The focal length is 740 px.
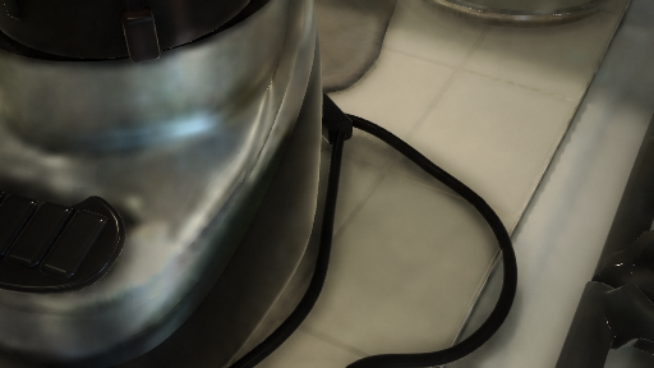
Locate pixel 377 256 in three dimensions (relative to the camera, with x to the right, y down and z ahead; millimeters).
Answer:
(25, 36, 365)

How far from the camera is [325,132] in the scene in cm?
41.1

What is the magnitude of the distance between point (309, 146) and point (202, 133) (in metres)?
0.055

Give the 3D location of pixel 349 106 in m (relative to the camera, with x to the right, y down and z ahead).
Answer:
(0.014, -0.047, 0.452)

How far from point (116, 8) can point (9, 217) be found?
9.5cm

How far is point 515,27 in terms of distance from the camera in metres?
0.510

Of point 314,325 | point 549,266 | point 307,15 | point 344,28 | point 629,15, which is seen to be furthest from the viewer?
point 629,15

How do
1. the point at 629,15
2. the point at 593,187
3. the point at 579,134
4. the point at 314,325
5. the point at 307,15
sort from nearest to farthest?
the point at 307,15 → the point at 314,325 → the point at 593,187 → the point at 579,134 → the point at 629,15

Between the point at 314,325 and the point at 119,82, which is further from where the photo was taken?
the point at 314,325

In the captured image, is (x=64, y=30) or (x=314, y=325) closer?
(x=64, y=30)

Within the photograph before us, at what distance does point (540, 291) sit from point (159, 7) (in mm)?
230

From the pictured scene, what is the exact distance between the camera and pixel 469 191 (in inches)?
15.25

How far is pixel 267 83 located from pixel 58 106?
81 mm

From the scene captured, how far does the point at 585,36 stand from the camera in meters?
0.503

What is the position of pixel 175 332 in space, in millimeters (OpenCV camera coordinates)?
(-58, 57, 281)

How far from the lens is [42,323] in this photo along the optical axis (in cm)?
27.4

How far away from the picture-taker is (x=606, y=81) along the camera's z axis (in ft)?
1.600

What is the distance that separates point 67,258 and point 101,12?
0.293 feet

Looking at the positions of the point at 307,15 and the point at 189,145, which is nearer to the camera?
the point at 189,145

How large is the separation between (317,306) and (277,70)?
0.371 ft

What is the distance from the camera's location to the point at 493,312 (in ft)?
1.087

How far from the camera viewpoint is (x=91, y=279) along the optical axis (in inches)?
10.38

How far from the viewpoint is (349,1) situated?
52.8cm
